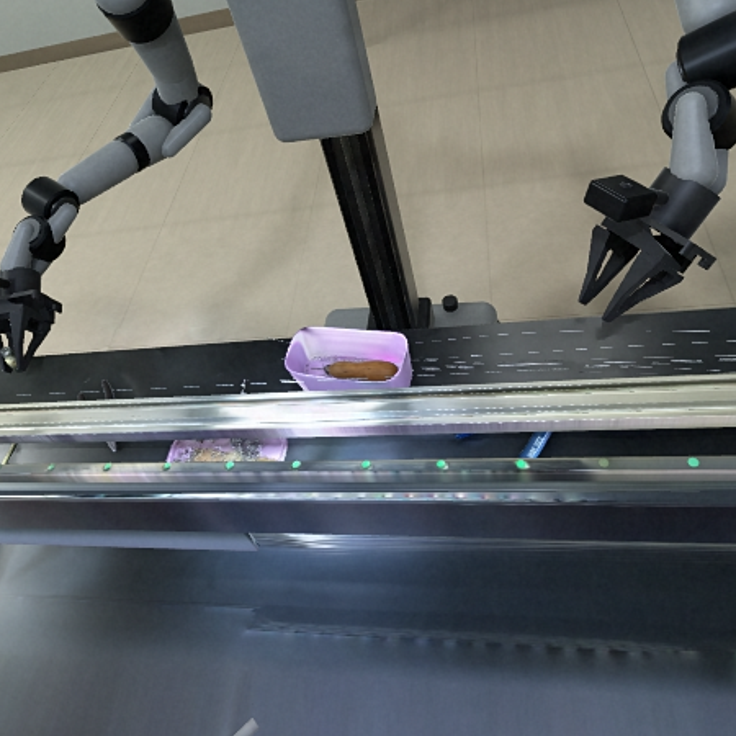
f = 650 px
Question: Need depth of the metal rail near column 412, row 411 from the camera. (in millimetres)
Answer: 615 millimeters.

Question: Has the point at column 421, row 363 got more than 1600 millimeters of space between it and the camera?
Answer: No.

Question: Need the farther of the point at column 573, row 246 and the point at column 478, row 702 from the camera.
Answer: The point at column 573, row 246.

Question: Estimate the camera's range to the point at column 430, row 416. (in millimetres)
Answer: 616 millimeters.

